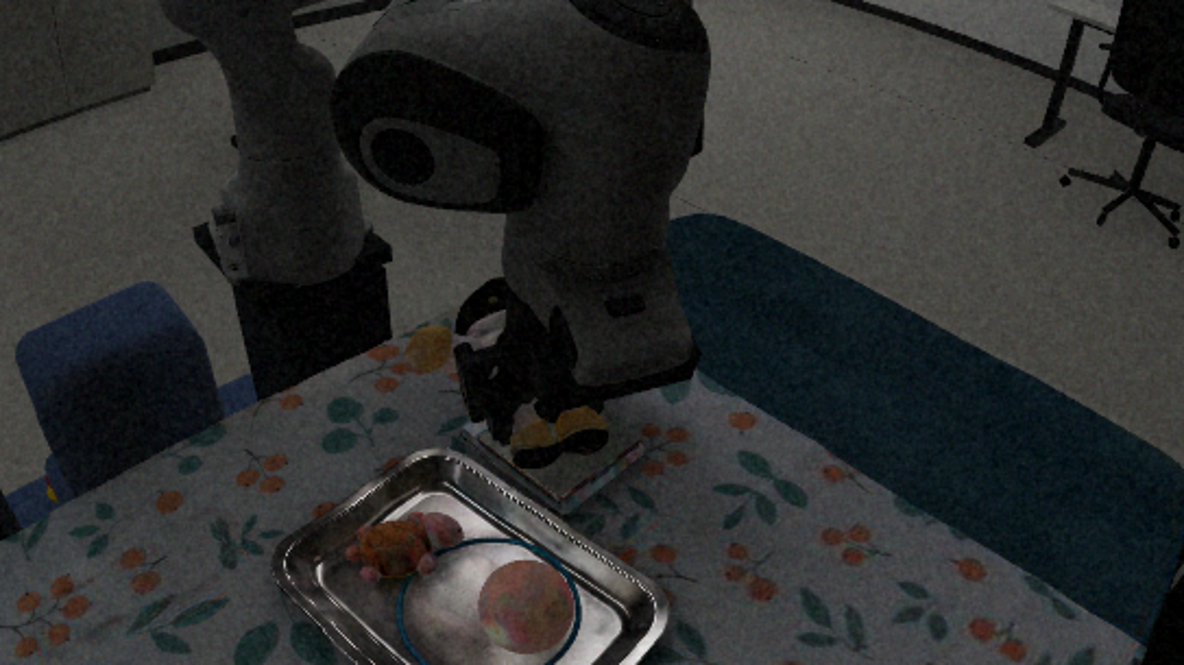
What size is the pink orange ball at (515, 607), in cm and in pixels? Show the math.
True size ≈ 6.1 cm
Opposite edges: (477, 607), (572, 607)
Apparent size = 572 − 477 = 95 px
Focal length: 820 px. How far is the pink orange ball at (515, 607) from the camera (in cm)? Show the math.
Depth = focal length × true size / apparent size = 820 × 6.1 / 95 = 52.7 cm
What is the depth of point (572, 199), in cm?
38.2
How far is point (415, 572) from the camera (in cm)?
56.1
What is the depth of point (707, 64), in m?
0.36
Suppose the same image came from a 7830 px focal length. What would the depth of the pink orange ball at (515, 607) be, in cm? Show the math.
Depth = focal length × true size / apparent size = 7830 × 6.1 / 95 = 502.8 cm
